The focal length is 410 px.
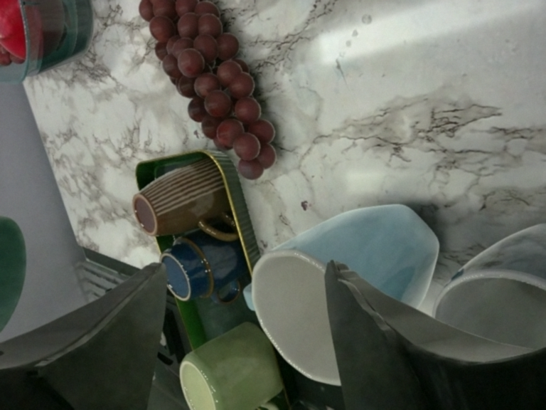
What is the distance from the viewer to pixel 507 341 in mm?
216

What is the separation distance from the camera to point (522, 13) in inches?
8.09

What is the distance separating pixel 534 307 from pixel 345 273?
0.543 feet

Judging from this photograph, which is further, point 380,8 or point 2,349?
point 380,8

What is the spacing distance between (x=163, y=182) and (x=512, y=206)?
0.918 ft

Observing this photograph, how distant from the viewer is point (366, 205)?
0.31 m

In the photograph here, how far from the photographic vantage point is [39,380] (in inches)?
2.49

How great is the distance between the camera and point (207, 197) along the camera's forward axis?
389 mm

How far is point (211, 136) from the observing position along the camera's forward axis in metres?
0.34

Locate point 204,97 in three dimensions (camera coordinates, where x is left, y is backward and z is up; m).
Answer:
(0.056, -0.332, 0.087)

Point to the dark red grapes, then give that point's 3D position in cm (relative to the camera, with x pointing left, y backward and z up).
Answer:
[197, 31], at (6.2, -33.7, 14.3)

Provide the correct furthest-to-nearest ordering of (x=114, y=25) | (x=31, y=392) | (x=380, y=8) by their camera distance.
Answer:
(x=114, y=25) → (x=380, y=8) → (x=31, y=392)

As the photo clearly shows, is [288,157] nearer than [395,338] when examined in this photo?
No

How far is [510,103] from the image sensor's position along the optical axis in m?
0.22

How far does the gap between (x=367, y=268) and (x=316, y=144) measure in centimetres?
14.0

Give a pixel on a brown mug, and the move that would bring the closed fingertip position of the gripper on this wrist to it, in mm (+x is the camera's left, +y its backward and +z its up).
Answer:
(176,209), offset (78, -233, 13)

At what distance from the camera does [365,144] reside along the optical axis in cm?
29.4

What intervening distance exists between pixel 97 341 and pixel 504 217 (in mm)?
238

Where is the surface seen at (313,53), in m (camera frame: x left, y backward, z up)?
(-0.029, -0.299, 0.111)
